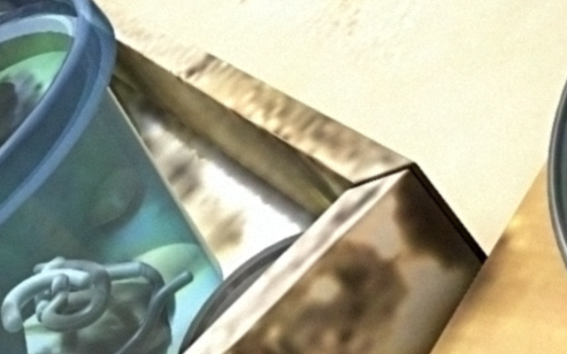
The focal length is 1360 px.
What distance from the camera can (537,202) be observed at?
18.9cm

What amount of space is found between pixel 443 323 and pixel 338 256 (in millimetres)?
21

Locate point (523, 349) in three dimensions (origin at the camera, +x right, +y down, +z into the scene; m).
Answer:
(0.030, 0.022, 0.171)

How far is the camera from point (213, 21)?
35.8cm

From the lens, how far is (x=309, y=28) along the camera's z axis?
32.1 cm

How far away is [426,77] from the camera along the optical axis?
10.75 inches

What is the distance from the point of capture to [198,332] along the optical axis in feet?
0.739

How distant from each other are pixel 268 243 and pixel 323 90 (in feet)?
0.185

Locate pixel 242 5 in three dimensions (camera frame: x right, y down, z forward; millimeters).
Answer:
(-11, -44, 354)

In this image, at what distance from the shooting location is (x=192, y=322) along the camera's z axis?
227mm

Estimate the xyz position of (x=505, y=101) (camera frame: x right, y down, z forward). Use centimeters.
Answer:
(4.1, -1.4, 25.0)

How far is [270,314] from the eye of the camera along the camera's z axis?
183 mm

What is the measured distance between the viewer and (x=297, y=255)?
7.34 inches

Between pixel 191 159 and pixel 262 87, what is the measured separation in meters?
0.067

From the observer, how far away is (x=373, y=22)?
303 millimetres
